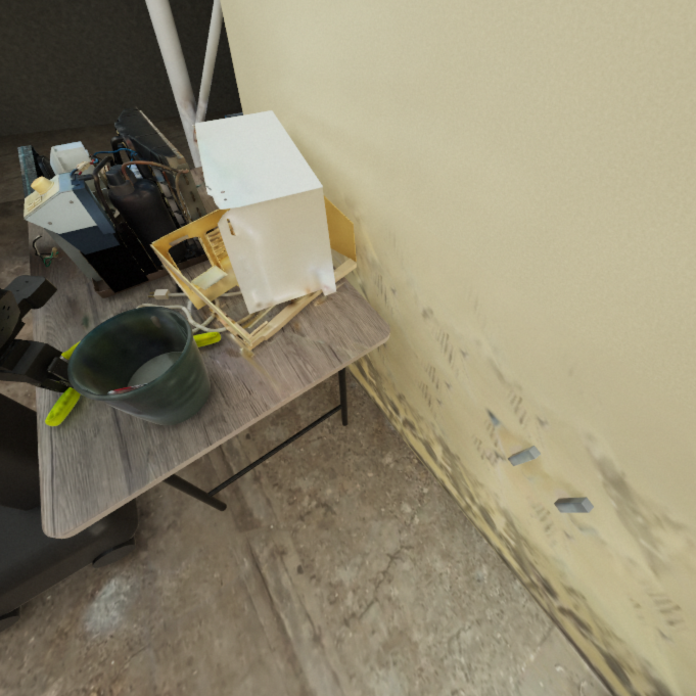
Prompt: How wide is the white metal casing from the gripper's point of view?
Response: 19.9cm

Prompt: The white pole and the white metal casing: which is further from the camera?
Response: The white pole

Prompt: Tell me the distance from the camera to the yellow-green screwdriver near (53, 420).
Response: 54.7cm

